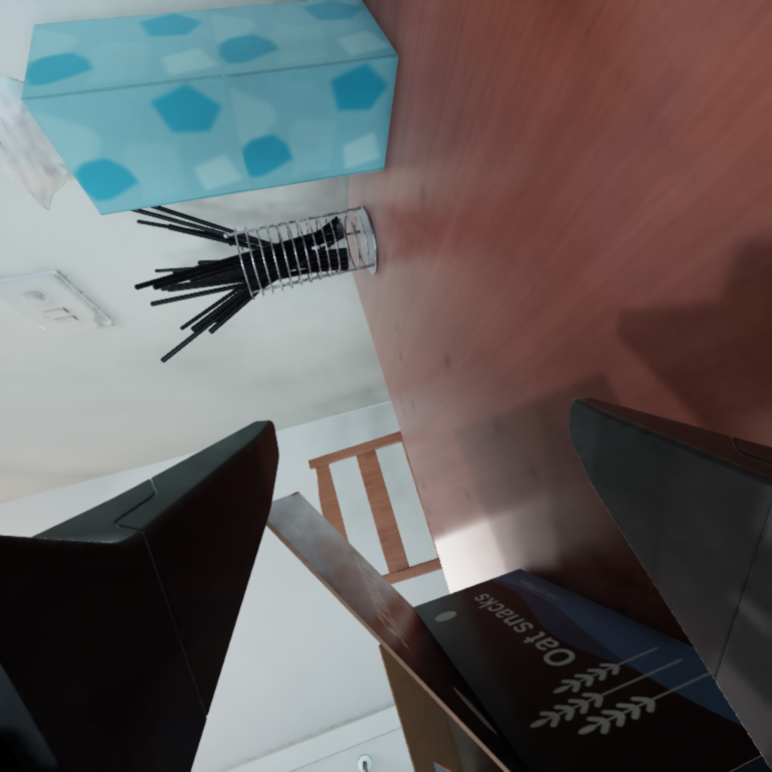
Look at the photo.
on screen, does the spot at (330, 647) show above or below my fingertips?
below
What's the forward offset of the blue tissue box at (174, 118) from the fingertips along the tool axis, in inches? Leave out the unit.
11.0
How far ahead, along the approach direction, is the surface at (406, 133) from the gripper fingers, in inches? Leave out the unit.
11.9
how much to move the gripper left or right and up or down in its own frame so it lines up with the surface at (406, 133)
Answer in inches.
0.6 to the right, then 4.1 up
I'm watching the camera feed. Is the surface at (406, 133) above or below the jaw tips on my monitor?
above
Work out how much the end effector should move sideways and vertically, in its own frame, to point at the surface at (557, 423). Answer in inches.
3.4 to the right, then 2.3 down
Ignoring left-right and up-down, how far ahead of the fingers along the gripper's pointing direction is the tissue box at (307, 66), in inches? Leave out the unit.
11.1
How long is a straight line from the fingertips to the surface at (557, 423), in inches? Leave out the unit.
6.1
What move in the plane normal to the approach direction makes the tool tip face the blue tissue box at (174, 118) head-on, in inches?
6.1 to the left, then 4.3 up
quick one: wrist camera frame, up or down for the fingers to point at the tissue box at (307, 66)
up
